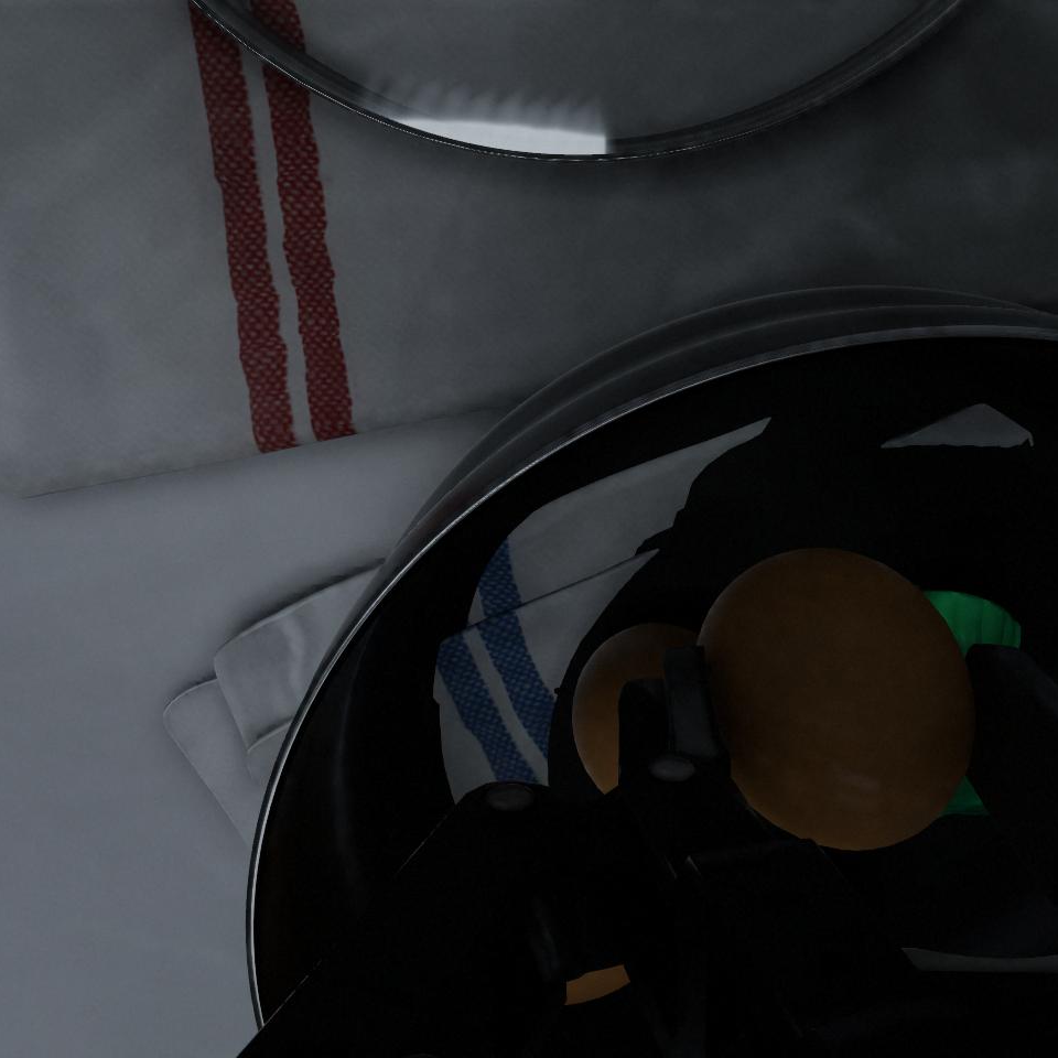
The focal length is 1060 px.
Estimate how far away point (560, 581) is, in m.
0.28
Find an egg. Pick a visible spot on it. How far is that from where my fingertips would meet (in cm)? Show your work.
Where the fingertips would meet: pixel (828, 700), depth ≈ 16.7 cm
Egg: pixel (852, 680), depth ≈ 14.2 cm
Forward = object depth − fingertip depth = 14.2 − 16.7 = -2.5 cm
Right of the fingertips ≈ -0.2 cm
Down from the fingertips ≈ -0.7 cm
Total distance = √(forward² + right² + down²) = √((-2.5)² + (-0.2)² + (-0.7)²) = 2.6 cm
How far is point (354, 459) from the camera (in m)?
0.28
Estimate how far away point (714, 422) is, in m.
0.27
